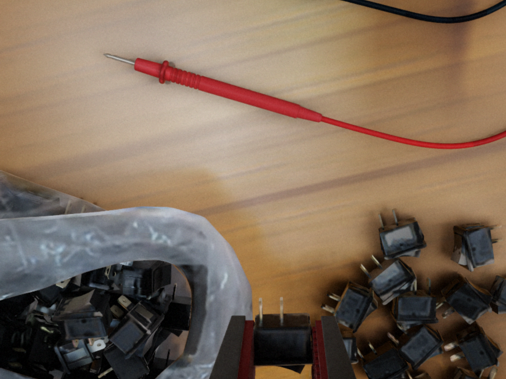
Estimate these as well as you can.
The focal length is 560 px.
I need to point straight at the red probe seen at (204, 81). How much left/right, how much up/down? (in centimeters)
left 3.6 centimetres; up 7.9 centimetres

